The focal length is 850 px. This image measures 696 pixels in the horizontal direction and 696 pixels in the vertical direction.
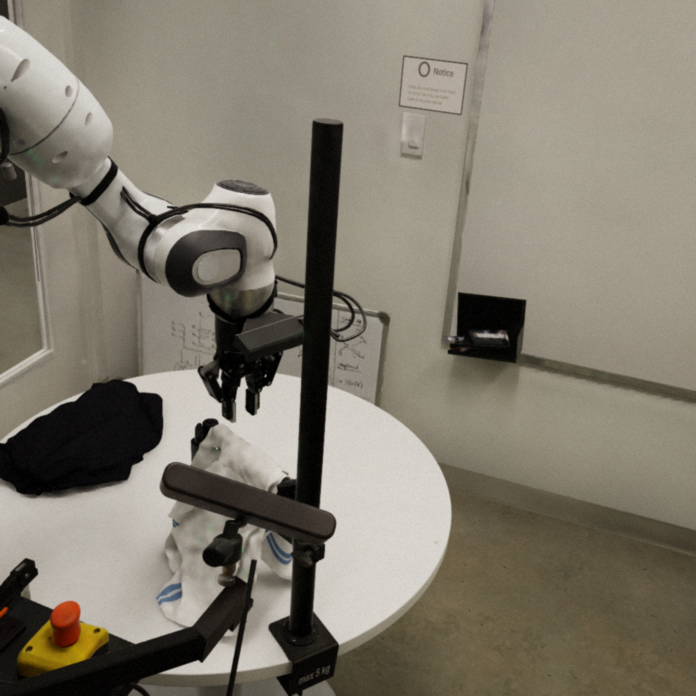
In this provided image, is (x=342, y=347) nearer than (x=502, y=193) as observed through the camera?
No

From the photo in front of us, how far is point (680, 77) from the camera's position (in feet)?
6.815

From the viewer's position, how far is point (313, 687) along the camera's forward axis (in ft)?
6.739

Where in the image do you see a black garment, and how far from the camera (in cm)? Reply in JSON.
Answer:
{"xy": [105, 419], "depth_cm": 165.3}

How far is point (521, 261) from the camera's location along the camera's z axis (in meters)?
2.411

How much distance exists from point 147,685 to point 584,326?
1.503m

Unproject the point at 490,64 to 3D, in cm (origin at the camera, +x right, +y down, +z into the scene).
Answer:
(37.4, -74.4, 222.4)

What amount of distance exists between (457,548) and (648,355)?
804 millimetres

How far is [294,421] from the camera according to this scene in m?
1.813

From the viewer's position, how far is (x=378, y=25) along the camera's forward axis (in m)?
2.298

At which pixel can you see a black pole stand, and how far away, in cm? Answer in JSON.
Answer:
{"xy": [321, 170], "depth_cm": 93.8}

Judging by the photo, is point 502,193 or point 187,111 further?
point 187,111

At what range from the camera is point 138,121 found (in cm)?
269.0

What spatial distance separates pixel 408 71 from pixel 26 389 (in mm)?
1573

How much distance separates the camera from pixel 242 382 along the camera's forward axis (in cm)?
194.7

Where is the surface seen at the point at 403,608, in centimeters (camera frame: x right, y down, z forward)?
(8.9, 41.8, 135.7)

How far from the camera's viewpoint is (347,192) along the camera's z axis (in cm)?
253.2

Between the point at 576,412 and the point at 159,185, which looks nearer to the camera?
the point at 576,412

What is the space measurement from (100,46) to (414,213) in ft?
3.666
